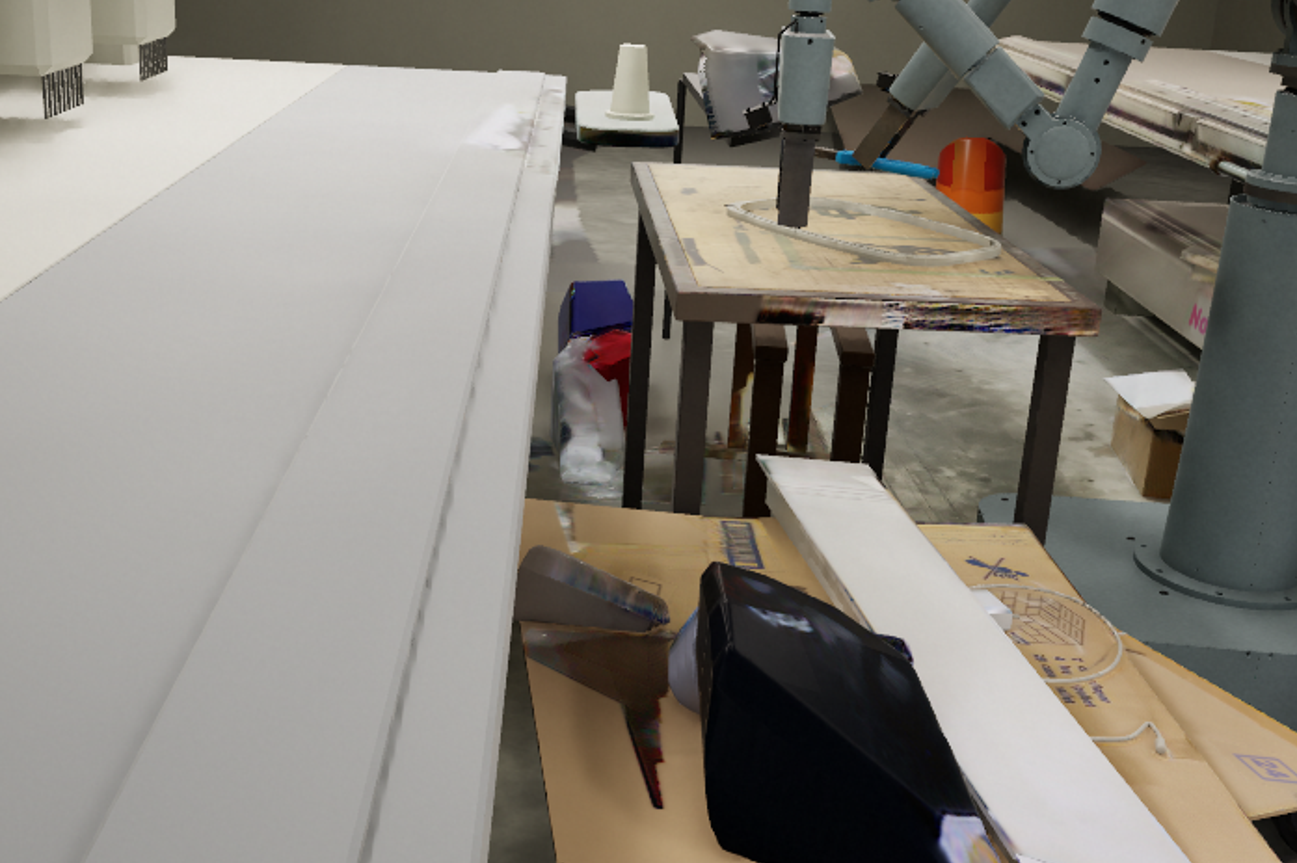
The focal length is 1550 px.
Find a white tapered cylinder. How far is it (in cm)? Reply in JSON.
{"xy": [635, 66], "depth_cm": 259.5}
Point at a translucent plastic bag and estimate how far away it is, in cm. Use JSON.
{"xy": [590, 397], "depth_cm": 344.2}
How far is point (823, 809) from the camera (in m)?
1.054
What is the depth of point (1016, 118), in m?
1.513
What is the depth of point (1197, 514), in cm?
204.4
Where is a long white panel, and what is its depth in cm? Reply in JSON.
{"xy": [955, 650], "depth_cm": 131.1}
